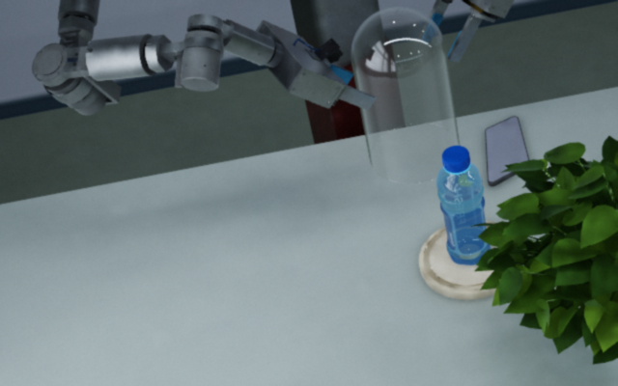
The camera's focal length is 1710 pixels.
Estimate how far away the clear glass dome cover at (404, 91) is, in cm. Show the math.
True size ≈ 29.1 cm
Edge pixels: (390, 6), (420, 183)
Size in the image = √((420 - 390)² + (183 - 6)²) = 180 px
Depth = focal length · true size / size in the image = 1710 · 29.1 / 180 = 276.4 cm
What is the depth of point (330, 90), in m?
2.483
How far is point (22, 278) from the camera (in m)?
2.850
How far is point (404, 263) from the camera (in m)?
2.729
